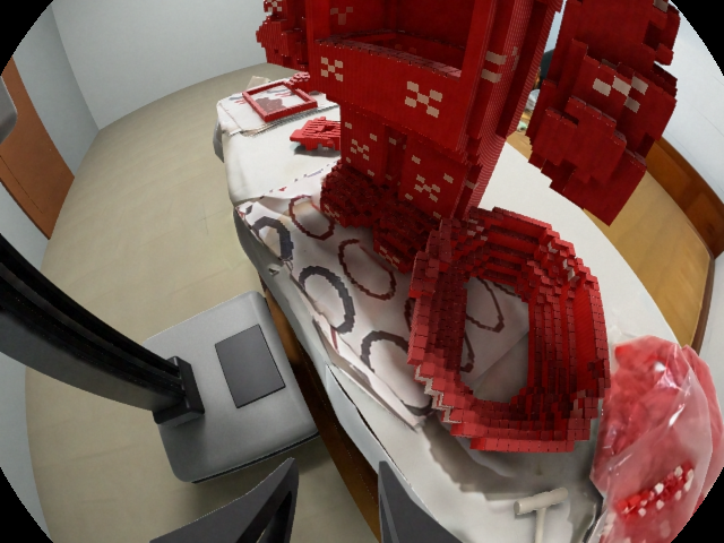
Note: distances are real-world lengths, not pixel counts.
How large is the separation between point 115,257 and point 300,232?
1504mm

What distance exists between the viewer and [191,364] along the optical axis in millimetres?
680

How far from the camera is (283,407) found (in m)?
0.639

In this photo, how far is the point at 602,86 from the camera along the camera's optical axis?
62 mm

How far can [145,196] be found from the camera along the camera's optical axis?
1347 millimetres

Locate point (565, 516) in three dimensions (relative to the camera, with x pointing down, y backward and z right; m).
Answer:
(0.191, -0.119, 0.158)

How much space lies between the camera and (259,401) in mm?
644

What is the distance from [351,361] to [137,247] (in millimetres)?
1499

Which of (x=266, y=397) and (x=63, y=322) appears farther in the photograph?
(x=266, y=397)

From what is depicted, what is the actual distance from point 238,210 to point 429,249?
199 millimetres

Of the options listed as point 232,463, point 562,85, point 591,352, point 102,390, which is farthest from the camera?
point 232,463

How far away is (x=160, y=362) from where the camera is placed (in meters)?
0.512

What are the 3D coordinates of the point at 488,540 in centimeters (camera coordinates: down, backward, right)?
(18.7, -11.9, 8.8)

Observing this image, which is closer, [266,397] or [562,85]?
[562,85]

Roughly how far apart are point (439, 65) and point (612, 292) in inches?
11.70

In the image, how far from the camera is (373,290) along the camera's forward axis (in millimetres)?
224

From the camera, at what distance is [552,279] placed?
20.4cm

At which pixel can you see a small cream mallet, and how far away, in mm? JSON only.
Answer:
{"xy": [539, 499], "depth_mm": 124}
